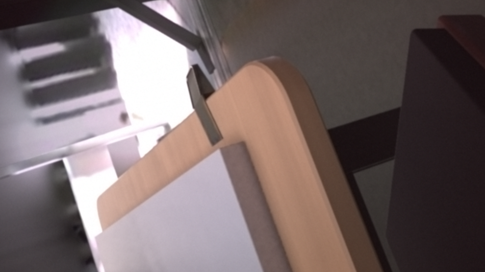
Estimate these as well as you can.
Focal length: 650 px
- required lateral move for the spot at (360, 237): right
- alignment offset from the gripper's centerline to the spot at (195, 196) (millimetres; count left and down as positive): [-1, 254]
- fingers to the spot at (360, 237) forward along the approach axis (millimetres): 231
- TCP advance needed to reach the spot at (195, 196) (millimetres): 347
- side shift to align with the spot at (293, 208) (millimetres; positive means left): -61
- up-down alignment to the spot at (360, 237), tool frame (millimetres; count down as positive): 198
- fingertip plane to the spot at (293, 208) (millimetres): 267
